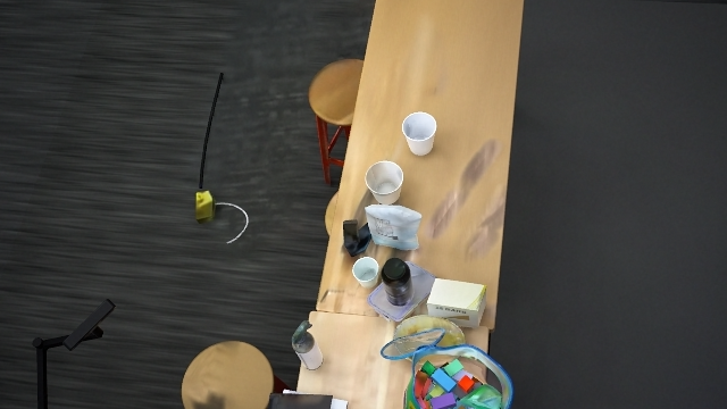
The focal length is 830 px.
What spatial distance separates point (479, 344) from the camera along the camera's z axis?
2.662m

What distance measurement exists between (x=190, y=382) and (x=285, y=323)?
84.9 cm

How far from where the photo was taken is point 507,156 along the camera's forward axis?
117.34 inches

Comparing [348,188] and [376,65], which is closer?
[348,188]

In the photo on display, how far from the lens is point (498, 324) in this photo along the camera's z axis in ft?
12.213

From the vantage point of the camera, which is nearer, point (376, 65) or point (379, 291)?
point (379, 291)

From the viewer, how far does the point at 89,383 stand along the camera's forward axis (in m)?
3.807

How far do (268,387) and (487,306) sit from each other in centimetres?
86.5

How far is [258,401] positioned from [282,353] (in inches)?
31.22

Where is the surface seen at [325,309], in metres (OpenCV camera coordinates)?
(-0.128, 0.352, 2.780)

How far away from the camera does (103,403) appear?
375.5 cm

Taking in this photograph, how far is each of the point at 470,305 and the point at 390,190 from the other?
589 millimetres

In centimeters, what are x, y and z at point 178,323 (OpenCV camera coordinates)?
(-86.7, 55.8, 389.5)

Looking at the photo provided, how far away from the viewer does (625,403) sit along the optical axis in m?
3.502

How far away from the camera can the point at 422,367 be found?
241.8 centimetres

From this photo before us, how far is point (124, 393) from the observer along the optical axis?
3.766 metres

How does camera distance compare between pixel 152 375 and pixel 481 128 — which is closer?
pixel 481 128
